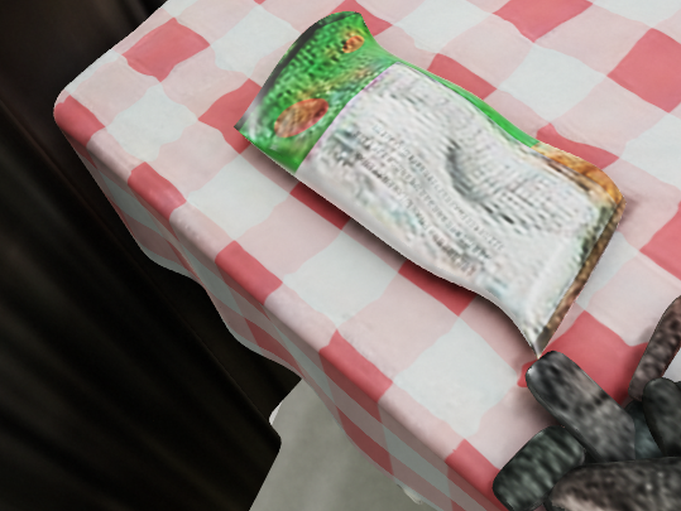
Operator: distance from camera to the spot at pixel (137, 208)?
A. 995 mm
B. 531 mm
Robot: B
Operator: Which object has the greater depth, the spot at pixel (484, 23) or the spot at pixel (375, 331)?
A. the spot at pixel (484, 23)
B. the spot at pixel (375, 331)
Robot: A
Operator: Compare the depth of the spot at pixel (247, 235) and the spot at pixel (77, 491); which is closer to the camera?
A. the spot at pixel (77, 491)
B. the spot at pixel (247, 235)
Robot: B
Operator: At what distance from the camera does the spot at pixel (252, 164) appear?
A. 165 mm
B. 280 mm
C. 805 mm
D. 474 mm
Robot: D
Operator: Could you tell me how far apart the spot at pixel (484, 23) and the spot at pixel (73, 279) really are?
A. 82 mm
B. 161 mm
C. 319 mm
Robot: C
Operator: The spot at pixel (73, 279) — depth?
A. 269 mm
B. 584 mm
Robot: B
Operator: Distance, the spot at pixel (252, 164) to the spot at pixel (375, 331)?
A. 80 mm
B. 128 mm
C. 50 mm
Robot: B
